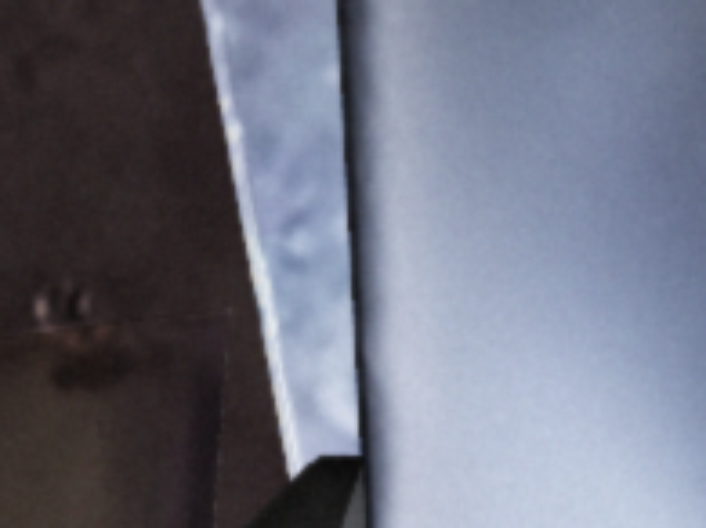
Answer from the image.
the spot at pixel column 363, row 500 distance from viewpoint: 0.09 metres
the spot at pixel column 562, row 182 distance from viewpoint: 0.08 metres
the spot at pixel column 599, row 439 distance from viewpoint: 0.08 metres
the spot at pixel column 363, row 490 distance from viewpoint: 0.09 metres
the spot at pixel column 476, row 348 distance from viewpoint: 0.08 metres
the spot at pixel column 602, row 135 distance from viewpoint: 0.07 metres
